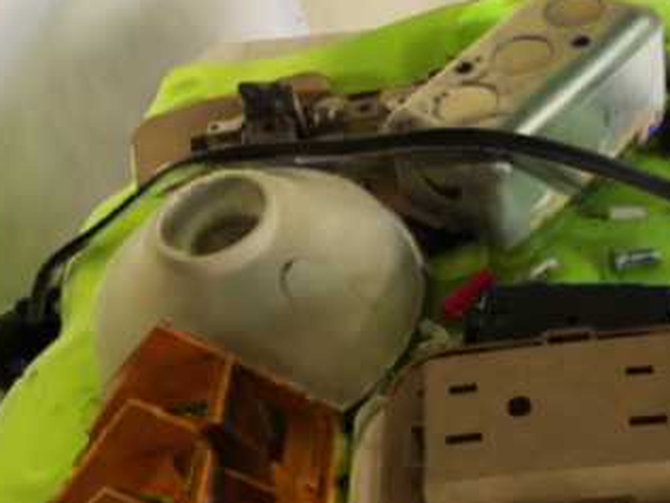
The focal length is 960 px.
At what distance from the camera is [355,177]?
36.6cm

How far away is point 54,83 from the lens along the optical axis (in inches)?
22.17

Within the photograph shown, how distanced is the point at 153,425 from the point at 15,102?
32.4 centimetres

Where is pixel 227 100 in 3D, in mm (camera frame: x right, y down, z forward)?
(-45, -65, 428)

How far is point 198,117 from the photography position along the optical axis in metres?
0.42

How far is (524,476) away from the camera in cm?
18.6

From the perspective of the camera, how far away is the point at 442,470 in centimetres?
19.3

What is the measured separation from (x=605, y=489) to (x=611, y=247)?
0.15 metres

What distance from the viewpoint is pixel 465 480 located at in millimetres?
189

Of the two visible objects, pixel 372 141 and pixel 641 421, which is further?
pixel 372 141

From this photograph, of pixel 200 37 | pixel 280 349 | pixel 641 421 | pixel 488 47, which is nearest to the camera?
pixel 641 421

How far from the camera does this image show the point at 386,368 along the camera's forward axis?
302 mm

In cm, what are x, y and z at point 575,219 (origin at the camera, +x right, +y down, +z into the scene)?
(8.4, -1.1, 33.1)

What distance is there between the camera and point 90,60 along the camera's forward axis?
600mm

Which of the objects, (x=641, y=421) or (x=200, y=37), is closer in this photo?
(x=641, y=421)

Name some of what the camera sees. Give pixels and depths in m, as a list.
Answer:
- orange compartmented plastic box [244, 495]: 0.270 m
- black cord [3, 338]: 0.424 m

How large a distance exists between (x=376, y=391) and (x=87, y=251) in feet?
0.49
